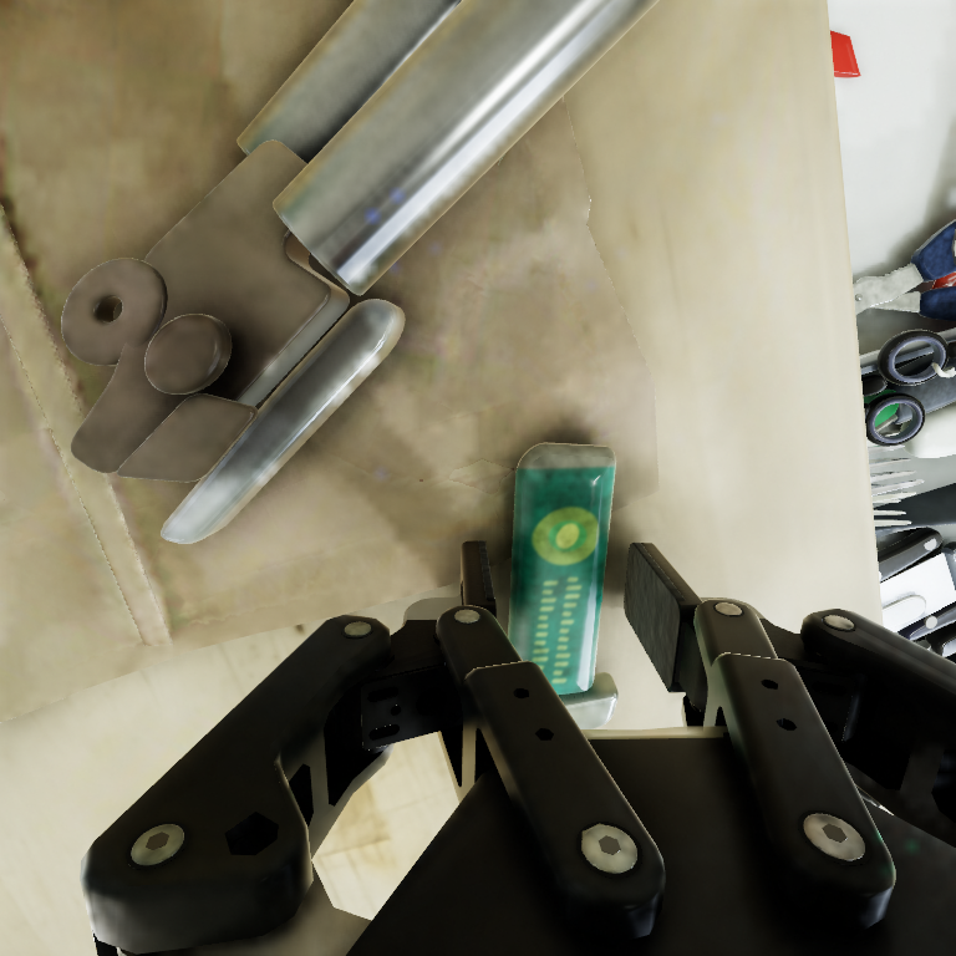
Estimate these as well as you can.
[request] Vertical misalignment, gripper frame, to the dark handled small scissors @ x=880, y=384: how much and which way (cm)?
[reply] up 2.9 centimetres
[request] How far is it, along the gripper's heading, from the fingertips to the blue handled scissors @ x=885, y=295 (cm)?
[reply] approximately 18.3 centimetres
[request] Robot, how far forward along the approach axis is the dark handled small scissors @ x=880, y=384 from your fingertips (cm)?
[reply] approximately 14.3 centimetres
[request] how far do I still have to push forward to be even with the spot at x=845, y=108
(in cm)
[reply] approximately 20.0 centimetres
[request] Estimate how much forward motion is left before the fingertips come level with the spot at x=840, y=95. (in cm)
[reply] approximately 20.0 centimetres
